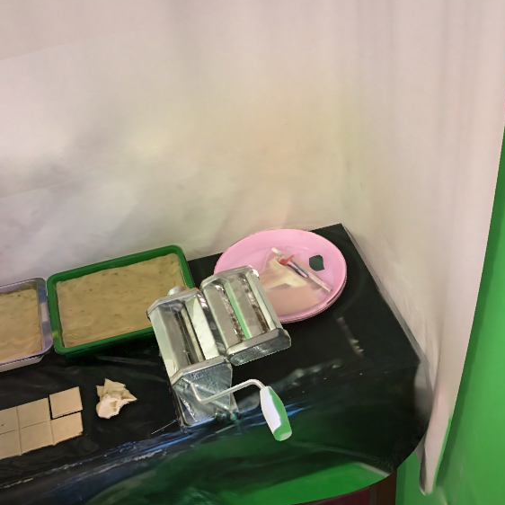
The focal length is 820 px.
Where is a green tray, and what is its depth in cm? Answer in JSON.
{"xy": [134, 282], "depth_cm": 160.3}
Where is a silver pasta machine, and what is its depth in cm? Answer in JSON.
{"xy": [233, 332], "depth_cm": 132.6}
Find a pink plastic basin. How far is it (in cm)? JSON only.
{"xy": [294, 243], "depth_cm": 166.2}
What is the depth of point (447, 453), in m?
1.48
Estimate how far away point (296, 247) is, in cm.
165.7
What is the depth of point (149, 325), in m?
1.49
